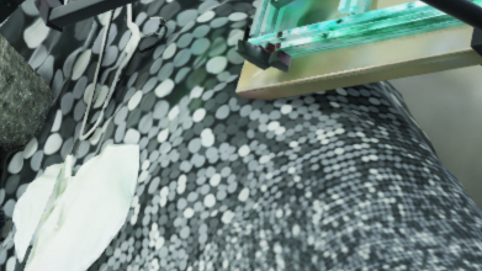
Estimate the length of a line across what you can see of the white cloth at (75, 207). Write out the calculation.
Actual size ≈ 29.6 cm
Edge pixels: (29, 254), (139, 145)
Apparent size = √((139 - 29)² + (254 - 145)²) = 155 px
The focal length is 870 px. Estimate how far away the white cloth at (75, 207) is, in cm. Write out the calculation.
Depth = focal length × actual size / apparent size = 870 × 29.6 / 155 = 166.1 cm
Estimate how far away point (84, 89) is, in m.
1.990
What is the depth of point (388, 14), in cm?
133.9
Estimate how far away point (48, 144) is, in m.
2.018
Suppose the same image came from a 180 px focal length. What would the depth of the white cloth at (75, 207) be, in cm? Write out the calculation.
Depth = focal length × actual size / apparent size = 180 × 29.6 / 155 = 34.4 cm
